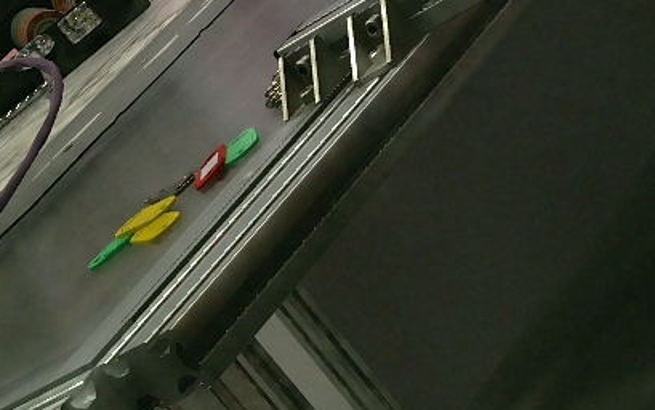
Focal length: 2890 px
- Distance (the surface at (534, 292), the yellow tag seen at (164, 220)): 2.0 m
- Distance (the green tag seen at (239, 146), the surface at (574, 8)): 2.2 m
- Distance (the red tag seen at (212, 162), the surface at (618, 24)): 2.2 m
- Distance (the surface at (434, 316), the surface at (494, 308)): 0.1 m
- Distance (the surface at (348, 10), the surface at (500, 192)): 2.0 m
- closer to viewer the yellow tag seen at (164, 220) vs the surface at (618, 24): the yellow tag seen at (164, 220)
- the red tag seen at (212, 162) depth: 1.4 m
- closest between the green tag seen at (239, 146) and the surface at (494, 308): the green tag seen at (239, 146)
